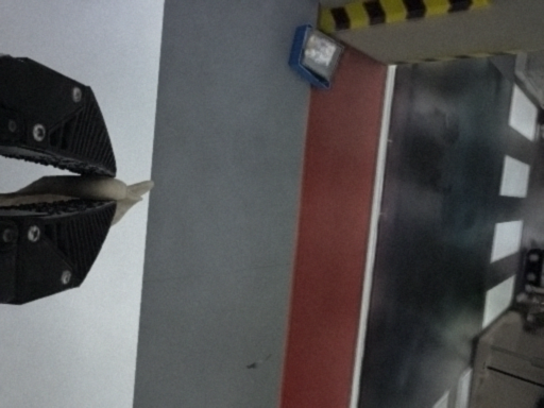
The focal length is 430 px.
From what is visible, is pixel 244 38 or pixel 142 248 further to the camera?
pixel 244 38

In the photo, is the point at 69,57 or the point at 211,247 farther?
the point at 211,247

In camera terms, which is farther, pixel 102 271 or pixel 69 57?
pixel 102 271

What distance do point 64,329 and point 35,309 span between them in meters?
0.047

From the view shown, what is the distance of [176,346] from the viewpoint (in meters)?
1.711

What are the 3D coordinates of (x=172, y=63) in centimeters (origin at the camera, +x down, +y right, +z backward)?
(-50.8, -35.8, -154.7)

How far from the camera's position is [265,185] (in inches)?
79.41

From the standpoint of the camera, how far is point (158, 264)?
5.244 ft

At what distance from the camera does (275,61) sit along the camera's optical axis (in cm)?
197.7

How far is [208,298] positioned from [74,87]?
1.742 metres

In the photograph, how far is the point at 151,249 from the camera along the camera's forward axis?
1566 mm

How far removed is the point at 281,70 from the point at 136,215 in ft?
5.185

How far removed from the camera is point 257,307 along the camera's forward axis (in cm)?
207.6

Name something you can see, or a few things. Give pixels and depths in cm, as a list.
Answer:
- blue bin (308,52): 204.3 cm

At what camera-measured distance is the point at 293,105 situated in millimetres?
2117

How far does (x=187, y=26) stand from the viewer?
1579 mm

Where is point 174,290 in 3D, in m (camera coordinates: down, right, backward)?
(0.337, -0.379, -1.671)

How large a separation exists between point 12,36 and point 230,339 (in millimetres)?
1697
